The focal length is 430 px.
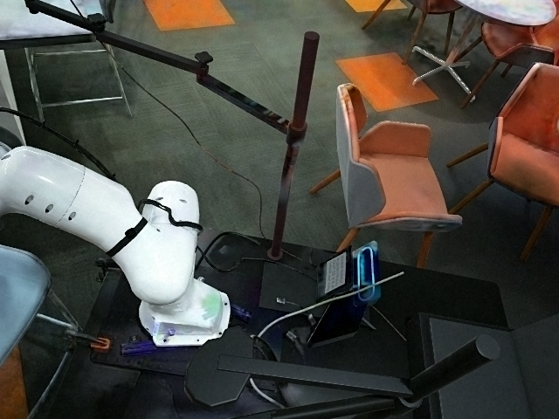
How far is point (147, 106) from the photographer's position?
269.1 centimetres

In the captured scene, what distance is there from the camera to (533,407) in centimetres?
105.4

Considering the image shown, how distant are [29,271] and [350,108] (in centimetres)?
126.1

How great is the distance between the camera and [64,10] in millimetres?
931

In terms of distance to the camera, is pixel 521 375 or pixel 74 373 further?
pixel 521 375

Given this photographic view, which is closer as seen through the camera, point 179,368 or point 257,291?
point 179,368

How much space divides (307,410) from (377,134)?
173.6cm

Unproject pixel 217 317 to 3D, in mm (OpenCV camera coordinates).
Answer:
(-149, 261, 1045)

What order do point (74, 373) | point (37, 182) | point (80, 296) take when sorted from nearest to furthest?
point (37, 182), point (74, 373), point (80, 296)

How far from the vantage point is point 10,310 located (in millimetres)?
1240

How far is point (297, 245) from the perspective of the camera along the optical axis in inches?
53.07

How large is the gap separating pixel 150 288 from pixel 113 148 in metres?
1.917

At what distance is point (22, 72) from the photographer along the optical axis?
265.7cm

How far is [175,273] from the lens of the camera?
746mm

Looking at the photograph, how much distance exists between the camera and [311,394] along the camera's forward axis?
1087 mm

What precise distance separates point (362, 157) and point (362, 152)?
4.4cm

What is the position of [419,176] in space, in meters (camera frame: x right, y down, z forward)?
(0.685, -0.160, 2.107)
